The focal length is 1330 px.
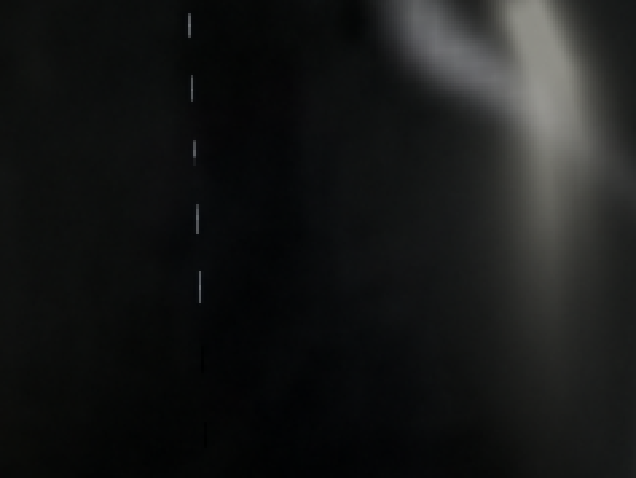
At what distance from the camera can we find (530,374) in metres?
0.070

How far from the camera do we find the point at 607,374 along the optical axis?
7.2cm

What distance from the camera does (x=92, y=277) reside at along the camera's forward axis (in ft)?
0.212

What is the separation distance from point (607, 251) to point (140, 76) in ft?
0.084

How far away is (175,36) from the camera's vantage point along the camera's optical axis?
6.2cm

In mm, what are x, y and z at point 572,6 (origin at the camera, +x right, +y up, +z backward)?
(12, 11, -66)

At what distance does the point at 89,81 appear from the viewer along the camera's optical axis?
0.205ft

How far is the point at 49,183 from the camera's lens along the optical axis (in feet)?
0.208

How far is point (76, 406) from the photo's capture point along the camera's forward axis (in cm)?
6.6

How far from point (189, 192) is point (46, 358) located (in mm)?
11

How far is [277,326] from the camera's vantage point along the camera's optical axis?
6.6 centimetres

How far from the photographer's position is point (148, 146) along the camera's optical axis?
0.208ft

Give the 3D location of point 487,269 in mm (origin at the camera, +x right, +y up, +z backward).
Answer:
(8, -1, -68)

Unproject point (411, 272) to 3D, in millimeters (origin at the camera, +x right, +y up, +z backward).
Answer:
(5, -2, -67)
